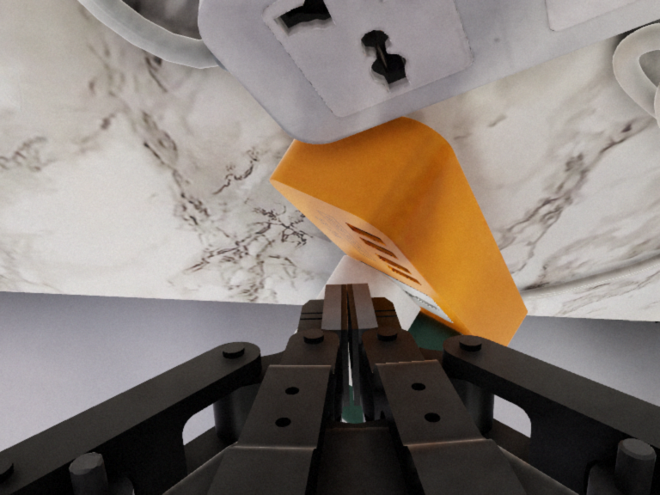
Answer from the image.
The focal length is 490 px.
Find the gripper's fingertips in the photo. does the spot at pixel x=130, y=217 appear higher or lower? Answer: In the photo, the spot at pixel x=130, y=217 appears higher than the gripper's fingertips.
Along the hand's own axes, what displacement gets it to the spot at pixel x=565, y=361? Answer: It needs 189 mm right, 139 mm down and 229 mm forward.
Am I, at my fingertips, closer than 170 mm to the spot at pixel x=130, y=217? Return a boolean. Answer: true
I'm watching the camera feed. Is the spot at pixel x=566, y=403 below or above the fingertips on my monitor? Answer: In the 2D image, the spot at pixel x=566, y=403 is below the fingertips.
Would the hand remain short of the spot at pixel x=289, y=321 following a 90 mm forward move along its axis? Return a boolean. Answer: true
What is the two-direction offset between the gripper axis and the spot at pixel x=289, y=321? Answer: To center the spot at pixel x=289, y=321 on the tool axis, the gripper moves 39 mm left and 93 mm down.
